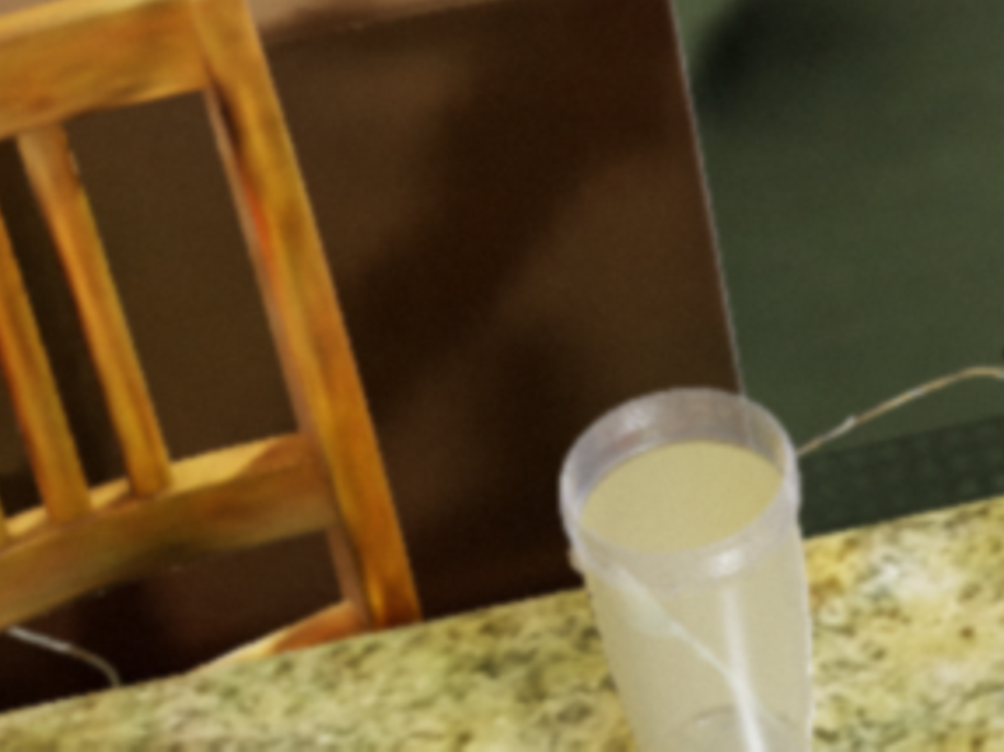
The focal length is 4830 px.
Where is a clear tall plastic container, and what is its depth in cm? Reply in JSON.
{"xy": [669, 494], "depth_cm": 209.9}
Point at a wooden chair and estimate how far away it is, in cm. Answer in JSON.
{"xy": [201, 36], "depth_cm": 252.6}
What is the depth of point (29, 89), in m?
2.517
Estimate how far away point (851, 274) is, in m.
3.825
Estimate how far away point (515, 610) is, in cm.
223.4
